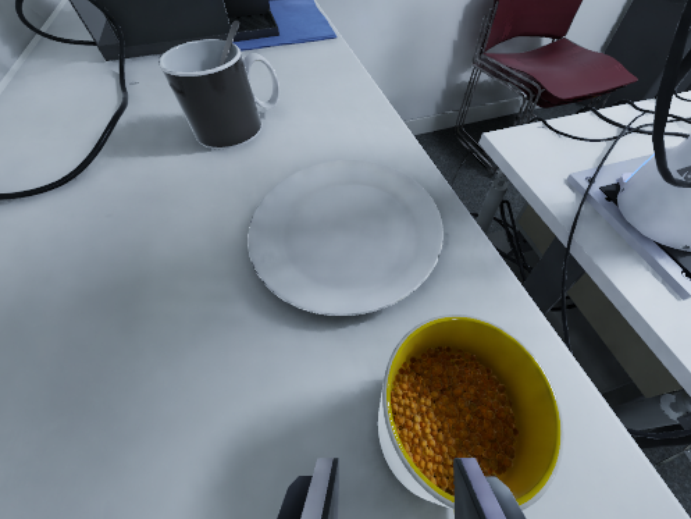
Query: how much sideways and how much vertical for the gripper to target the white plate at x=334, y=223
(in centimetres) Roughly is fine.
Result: 5 centimetres left and 10 centimetres up
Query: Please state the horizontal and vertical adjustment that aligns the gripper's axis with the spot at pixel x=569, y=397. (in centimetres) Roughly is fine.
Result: 14 centimetres right and 4 centimetres down
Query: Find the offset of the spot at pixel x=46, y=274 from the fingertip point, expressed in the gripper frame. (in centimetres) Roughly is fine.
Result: 31 centimetres left, 5 centimetres up and 20 centimetres forward
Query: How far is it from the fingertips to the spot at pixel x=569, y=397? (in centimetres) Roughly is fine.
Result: 20 centimetres
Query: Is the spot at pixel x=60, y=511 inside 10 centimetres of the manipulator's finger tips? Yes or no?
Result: no
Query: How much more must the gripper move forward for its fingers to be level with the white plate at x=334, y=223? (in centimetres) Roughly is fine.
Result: 23 centimetres
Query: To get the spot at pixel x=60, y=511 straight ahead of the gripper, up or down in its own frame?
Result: down
